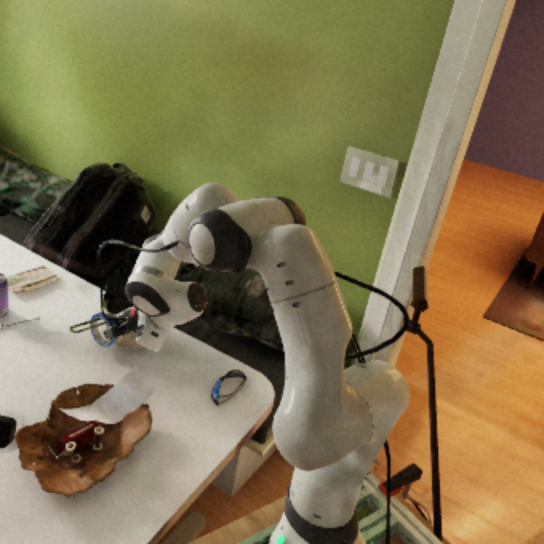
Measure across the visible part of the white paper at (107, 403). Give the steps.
Real size ≈ 17.5 cm
Edges: (80, 420), (148, 380)
Size in the image = √((148 − 80)² + (420 − 380)²) = 79 px
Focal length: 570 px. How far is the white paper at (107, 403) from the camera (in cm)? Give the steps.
Depth = focal length × real size / size in the image = 570 × 17.5 / 79 = 126.3 cm
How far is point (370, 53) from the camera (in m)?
1.703
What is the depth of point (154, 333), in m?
1.332
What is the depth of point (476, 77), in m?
1.514
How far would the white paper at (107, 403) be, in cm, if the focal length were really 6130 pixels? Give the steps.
Depth = focal length × real size / size in the image = 6130 × 17.5 / 79 = 1357.9 cm
